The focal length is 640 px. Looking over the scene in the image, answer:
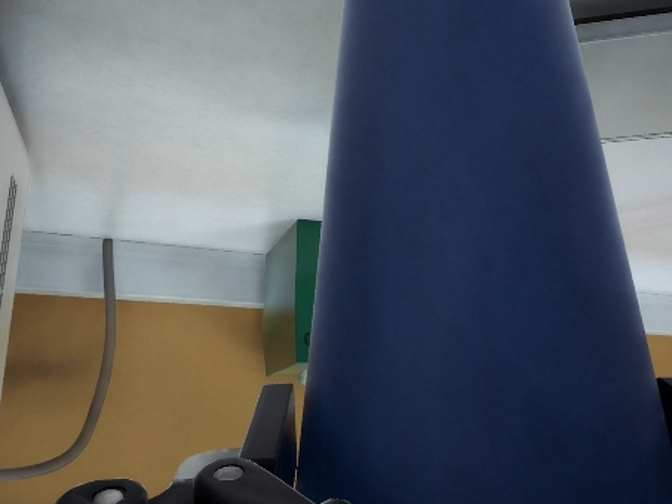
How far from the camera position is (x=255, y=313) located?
0.637 m

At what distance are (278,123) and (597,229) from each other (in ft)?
0.816

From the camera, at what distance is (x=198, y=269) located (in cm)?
60.3

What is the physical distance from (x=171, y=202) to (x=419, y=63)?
36.7 cm

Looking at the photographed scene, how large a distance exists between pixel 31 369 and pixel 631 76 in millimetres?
505

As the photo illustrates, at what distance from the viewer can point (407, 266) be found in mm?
127

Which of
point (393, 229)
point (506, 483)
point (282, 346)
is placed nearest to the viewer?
point (506, 483)

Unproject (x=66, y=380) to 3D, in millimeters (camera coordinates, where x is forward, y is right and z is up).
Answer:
(553, -236, -112)

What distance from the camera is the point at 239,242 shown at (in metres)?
0.585

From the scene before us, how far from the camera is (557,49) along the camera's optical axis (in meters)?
0.145

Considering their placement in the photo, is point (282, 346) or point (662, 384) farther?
point (282, 346)

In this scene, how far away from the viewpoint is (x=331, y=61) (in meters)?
0.295

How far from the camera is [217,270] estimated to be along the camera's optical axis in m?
0.610

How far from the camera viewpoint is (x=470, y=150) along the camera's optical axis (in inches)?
5.15

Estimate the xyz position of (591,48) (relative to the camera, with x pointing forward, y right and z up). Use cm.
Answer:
(24.7, 9.9, 7.9)

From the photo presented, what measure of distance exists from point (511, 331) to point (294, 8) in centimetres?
18.6

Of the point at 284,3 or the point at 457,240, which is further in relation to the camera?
the point at 284,3

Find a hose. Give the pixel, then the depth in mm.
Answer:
(103, 378), 508 mm
